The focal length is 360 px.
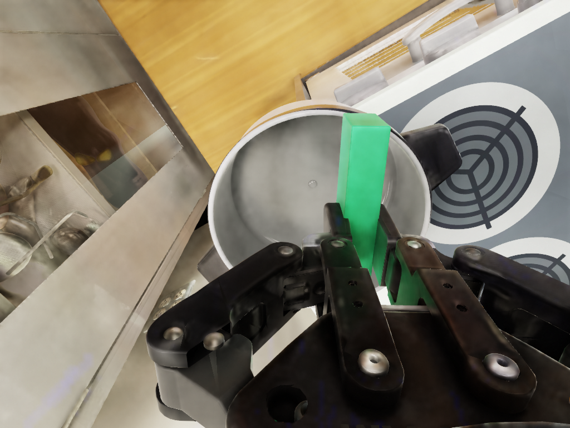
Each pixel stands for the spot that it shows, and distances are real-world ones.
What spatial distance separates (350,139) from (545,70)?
0.174 meters

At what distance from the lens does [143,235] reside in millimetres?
628

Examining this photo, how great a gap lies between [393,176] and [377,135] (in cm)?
12.1

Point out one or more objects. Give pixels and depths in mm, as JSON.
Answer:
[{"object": "green block", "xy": [360, 191], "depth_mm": 146}]

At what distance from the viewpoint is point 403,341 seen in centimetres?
8.8

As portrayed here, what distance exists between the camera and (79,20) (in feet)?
2.558

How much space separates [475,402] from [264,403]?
42 mm

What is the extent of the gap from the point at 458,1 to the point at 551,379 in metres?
0.332

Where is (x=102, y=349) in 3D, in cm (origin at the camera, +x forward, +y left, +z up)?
(45.0, 22.6, -16.7)

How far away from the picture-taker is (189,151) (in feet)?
3.187

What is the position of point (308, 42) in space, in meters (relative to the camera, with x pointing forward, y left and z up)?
(0.699, -0.044, 0.329)

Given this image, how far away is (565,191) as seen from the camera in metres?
0.261

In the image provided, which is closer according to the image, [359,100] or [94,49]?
[359,100]

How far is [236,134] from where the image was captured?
30.63 inches

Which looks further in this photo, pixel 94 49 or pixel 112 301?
pixel 94 49

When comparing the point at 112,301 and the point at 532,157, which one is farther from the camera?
the point at 112,301

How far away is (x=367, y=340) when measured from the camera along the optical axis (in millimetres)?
80

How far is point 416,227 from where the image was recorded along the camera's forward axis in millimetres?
215
